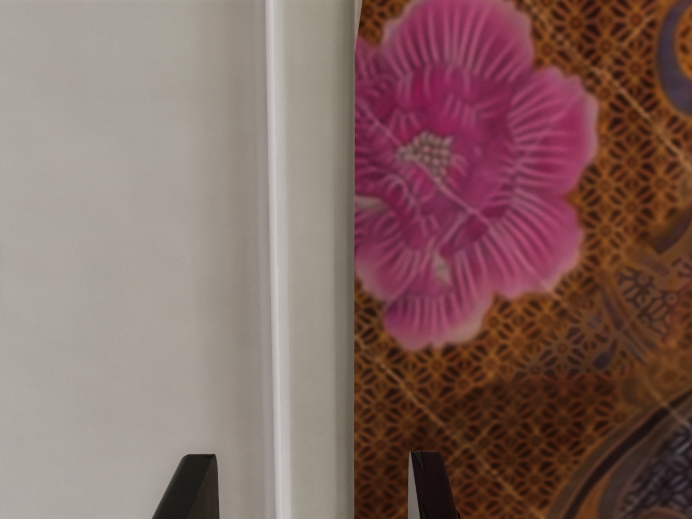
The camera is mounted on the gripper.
<question>What's the distance from my viewpoint to the spot at pixel x=67, y=379? In centimeters, please.</question>
<answer>19.6 centimeters</answer>
<question>what is distance of the spot at pixel x=10, y=396 to the camera
In centimeters, please.</question>
<answer>19.7 centimeters</answer>
<question>does the spot at pixel x=11, y=78 exceed 14 centimeters in distance from the camera</question>
<answer>yes</answer>
<question>How far back from the lens is the spot at pixel x=279, y=350? In centimeters, please.</question>
<answer>18.5 centimeters</answer>
<question>Estimate how far from the lens the spot at pixel x=196, y=428 is. In centimeters, please.</question>
<answer>19.8 centimeters</answer>
<question>what depth is the spot at pixel x=270, y=250 at
In centimeters, please.</question>
<answer>18.7 centimeters</answer>
<question>Quick one: depth of the spot at pixel x=214, y=380? In centimeters, please.</question>
<answer>19.6 centimeters</answer>
